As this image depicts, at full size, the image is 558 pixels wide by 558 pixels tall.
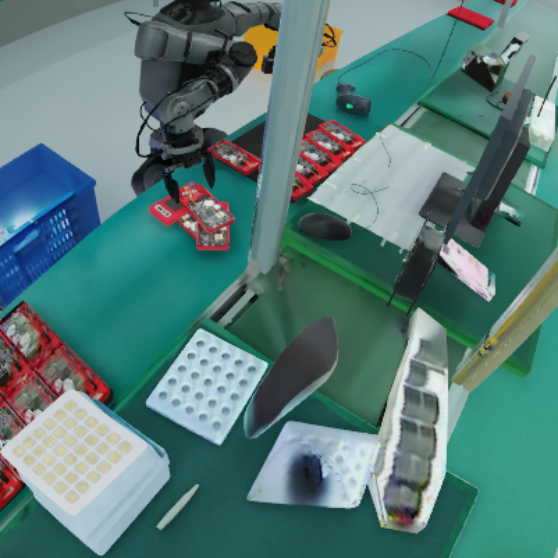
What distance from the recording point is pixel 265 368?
704mm

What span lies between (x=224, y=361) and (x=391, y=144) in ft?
2.54

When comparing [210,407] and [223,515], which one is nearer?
[223,515]

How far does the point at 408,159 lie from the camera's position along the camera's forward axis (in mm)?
1113

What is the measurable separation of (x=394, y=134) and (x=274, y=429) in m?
0.89

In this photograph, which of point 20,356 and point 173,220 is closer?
point 20,356

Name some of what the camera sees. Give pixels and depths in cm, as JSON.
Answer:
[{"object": "monitor", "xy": [511, 142], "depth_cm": 69.9}, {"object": "black angular machine", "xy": [494, 67], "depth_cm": 146.9}, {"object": "white sheet", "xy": [411, 152], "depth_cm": 113.6}]

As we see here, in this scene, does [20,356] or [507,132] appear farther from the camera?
[507,132]

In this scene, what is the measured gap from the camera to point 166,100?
77.6 cm

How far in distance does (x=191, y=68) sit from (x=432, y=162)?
66.4 cm

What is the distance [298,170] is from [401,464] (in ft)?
2.29

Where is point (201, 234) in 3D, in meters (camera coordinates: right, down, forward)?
(-0.154, -0.087, 0.867)

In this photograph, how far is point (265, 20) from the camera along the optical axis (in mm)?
1030

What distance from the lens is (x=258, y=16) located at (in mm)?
992

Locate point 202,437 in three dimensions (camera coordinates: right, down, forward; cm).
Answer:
(-11.4, 23.5, 62.7)

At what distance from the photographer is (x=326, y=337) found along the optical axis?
0.51m

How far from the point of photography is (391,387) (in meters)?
0.73

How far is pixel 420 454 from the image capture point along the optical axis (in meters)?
0.61
